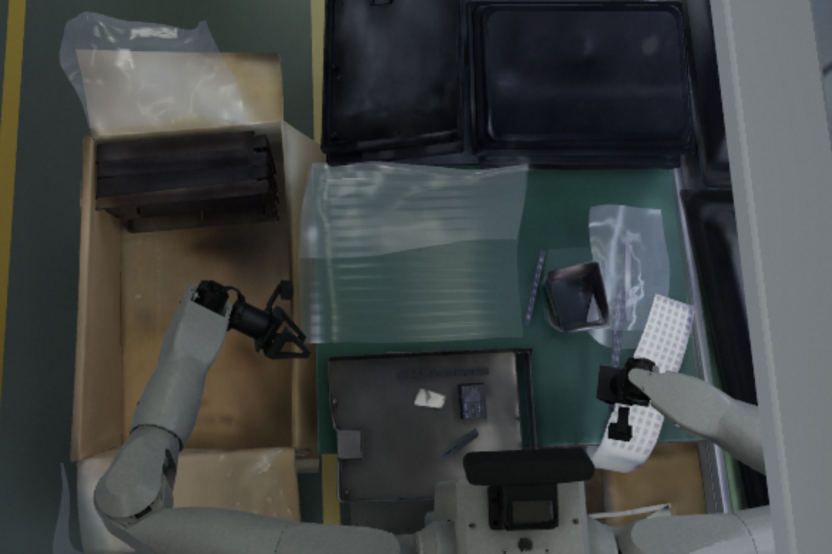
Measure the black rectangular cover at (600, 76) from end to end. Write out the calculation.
Real size ≈ 46.9 cm
Edge pixels: (468, 78), (689, 76)
Size in pixels = √((689 - 468)² + (78 - 76)²) = 221 px
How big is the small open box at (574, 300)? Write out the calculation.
Real size ≈ 14.0 cm
Edge pixels: (568, 266), (580, 331)
Size in pixels = √((580 - 568)² + (331 - 266)²) = 66 px
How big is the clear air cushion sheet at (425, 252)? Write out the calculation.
Real size ≈ 47.4 cm
Edge pixels: (298, 252), (517, 252)
Size in pixels = 517 - 298 = 219 px
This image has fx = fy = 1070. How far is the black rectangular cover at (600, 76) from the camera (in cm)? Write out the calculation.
Distance = focal length × real size / size in pixels = 1070 × 46.9 / 221 = 227.1 cm
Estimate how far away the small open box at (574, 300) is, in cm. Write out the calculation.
Distance = focal length × real size / size in pixels = 1070 × 14.0 / 66 = 227.0 cm
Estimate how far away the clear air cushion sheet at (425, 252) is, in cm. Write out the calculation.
Distance = focal length × real size / size in pixels = 1070 × 47.4 / 219 = 231.6 cm
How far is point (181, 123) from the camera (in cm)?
245.4
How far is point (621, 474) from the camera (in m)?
2.579
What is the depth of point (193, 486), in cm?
228.6
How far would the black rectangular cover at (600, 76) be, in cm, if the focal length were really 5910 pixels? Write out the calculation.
Distance = focal length × real size / size in pixels = 5910 × 46.9 / 221 = 1254.2 cm
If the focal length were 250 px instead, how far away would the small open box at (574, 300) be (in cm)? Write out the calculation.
Distance = focal length × real size / size in pixels = 250 × 14.0 / 66 = 53.0 cm
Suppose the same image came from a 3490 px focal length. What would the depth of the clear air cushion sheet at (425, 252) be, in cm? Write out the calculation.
Distance = focal length × real size / size in pixels = 3490 × 47.4 / 219 = 755.4 cm
